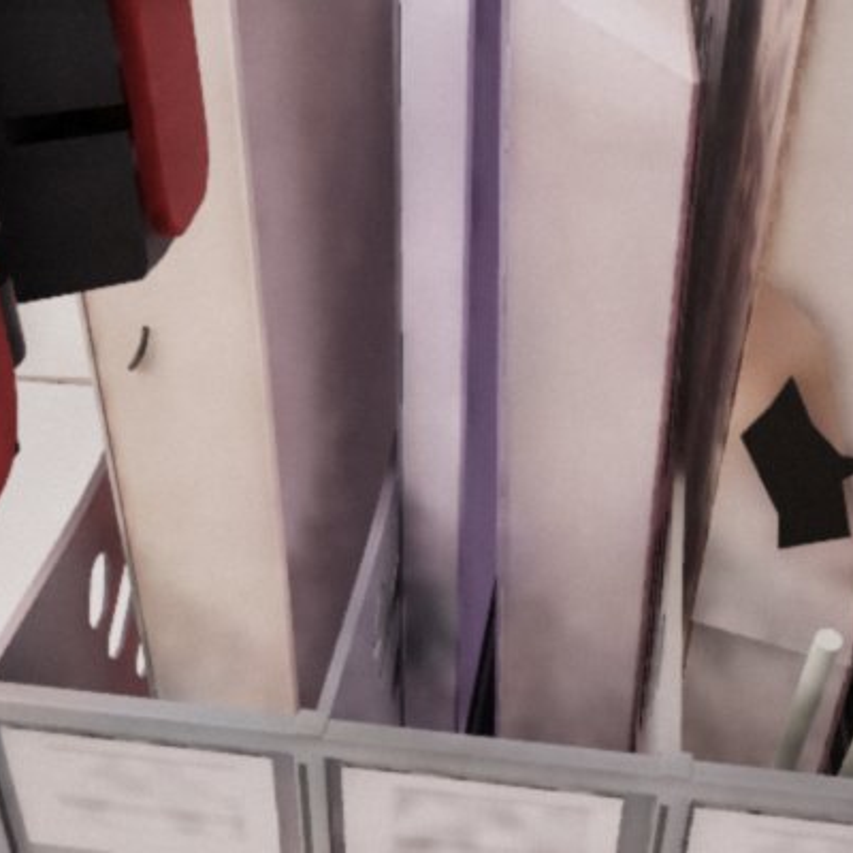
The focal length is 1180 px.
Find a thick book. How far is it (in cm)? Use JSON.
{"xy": [587, 161], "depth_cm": 26.0}
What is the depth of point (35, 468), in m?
0.493
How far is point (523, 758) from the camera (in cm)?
23.7
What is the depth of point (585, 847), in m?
0.251
